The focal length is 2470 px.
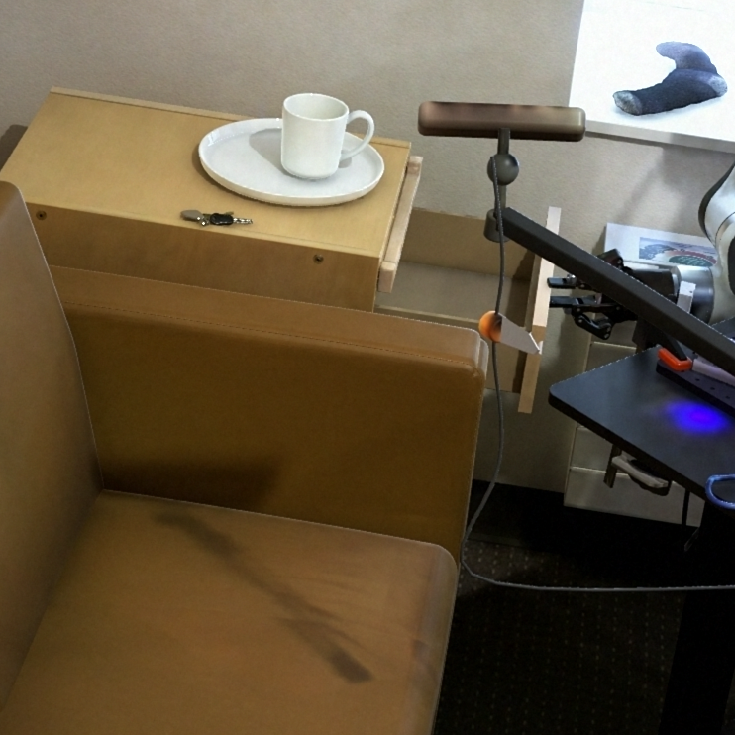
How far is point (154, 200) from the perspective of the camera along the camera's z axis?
339.4 cm

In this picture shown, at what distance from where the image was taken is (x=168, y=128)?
3.610m

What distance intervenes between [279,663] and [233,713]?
119mm

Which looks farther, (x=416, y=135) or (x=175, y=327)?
(x=416, y=135)

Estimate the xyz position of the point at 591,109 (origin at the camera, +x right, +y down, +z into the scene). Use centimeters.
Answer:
(33.9, -39.0, 373.6)

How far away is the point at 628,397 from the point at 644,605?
3.253 feet

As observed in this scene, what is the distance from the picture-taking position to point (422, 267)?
3.702m

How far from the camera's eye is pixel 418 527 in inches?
129.34

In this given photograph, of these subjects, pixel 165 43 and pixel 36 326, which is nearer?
pixel 36 326

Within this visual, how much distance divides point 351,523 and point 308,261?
1.173ft

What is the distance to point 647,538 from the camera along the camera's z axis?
404.3cm

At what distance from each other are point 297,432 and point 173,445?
169 millimetres

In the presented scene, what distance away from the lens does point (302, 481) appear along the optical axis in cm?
327.4

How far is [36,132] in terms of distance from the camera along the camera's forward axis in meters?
3.546

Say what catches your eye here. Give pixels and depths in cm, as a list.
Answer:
- keys (211,218): 334.3 cm
- mug (320,132): 344.1 cm

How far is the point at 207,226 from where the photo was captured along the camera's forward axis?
333.6 centimetres

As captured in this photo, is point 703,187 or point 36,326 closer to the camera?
point 36,326

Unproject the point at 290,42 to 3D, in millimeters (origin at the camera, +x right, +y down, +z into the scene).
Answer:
(-115, -489, 3717)
